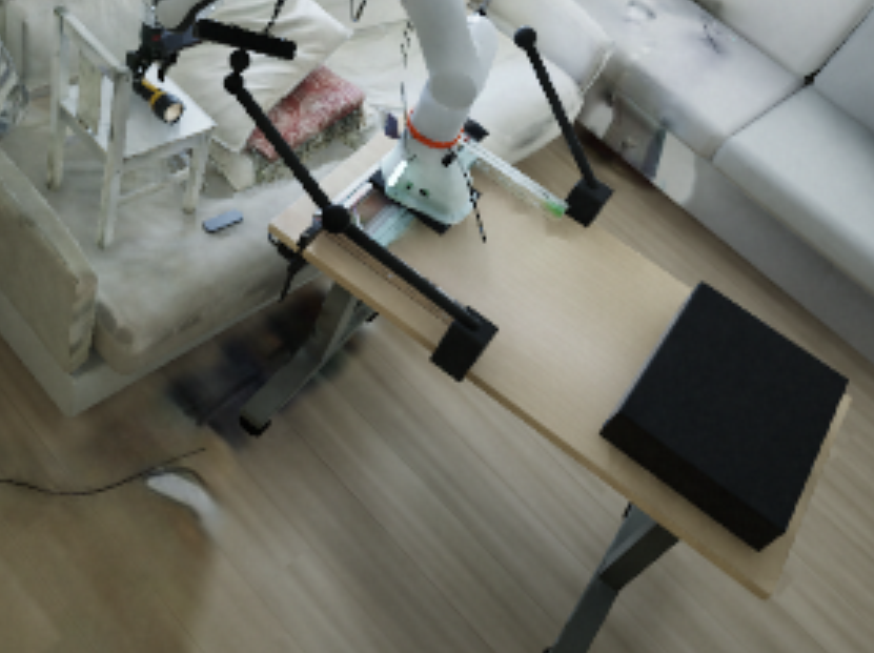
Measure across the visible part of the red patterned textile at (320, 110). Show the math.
Real size ≈ 20.2 cm
Opposite edges: (300, 83), (343, 141)
Size in the image = √((343 − 300)² + (141 − 83)²) = 72 px
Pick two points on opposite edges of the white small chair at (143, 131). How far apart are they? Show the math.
Real size ≈ 38.1 cm
Opposite edges: (51, 127), (210, 135)
Size in the image = √((210 − 51)² + (135 − 127)²) = 159 px
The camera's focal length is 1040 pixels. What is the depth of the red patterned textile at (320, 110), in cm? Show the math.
Depth = focal length × real size ÷ size in the image = 1040 × 20.2 ÷ 72 = 291.8 cm
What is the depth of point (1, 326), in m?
2.650
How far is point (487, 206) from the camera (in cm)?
240.8
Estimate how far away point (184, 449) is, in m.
2.661
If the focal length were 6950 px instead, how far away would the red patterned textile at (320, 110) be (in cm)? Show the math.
Depth = focal length × real size ÷ size in the image = 6950 × 20.2 ÷ 72 = 1949.9 cm
